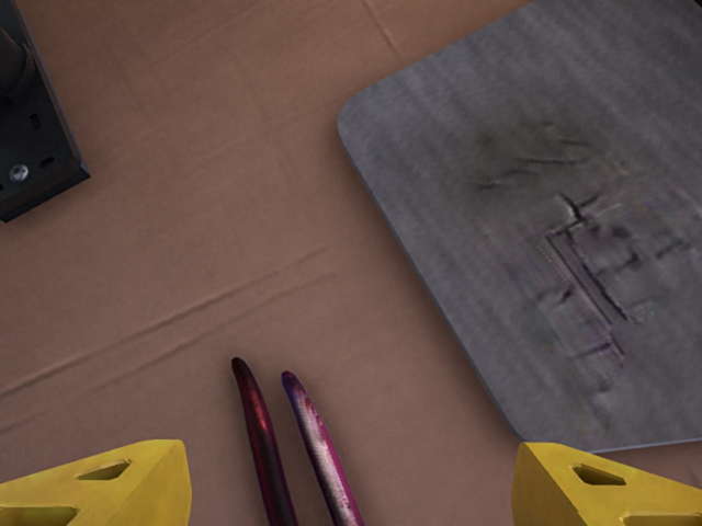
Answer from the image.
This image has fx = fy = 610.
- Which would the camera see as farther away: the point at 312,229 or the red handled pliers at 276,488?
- the point at 312,229
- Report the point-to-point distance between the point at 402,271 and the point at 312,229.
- 6.1 centimetres
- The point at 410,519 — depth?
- 29.5 centimetres
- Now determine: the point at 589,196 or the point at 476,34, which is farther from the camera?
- the point at 476,34
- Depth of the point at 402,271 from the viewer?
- 34.6 centimetres
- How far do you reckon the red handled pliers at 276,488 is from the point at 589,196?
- 22.0 centimetres
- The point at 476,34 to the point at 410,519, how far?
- 28.5 centimetres
